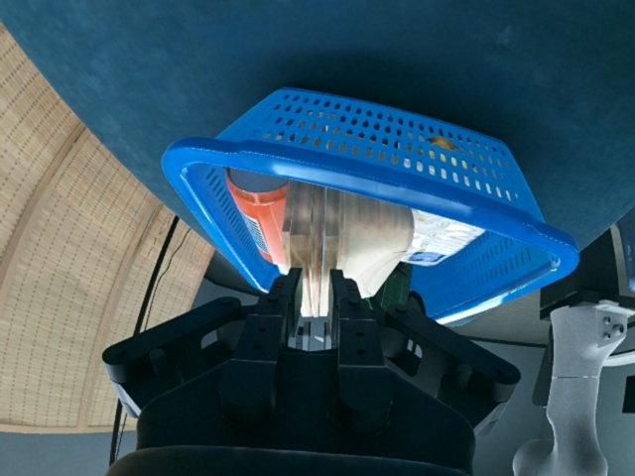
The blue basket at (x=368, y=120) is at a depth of 174 millimeters.
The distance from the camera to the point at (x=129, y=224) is 1018 millimeters.
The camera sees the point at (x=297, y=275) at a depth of 142 millimeters.
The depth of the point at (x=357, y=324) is 87 millimeters.
